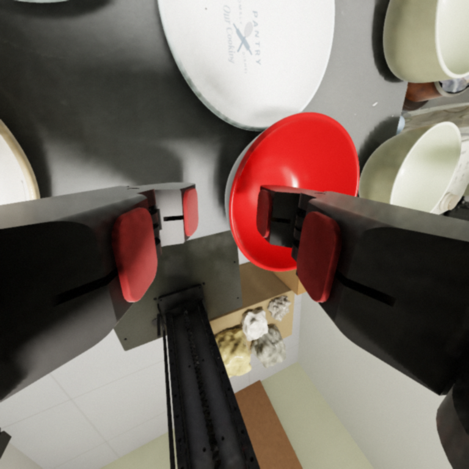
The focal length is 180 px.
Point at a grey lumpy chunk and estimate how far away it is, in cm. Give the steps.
Pixel: (275, 306)
Edges: (271, 313), (290, 302)
Size in pixels = sqrt((290 - 271)^2 + (313 - 302)^2) = 22 px
Actual size: about 11.9 cm
Distance from the camera = focal length * actual size / size in pixels = 180 * 11.9 / 22 = 97.4 cm
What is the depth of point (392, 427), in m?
1.136
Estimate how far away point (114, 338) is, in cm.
113.9
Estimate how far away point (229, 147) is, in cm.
22.4
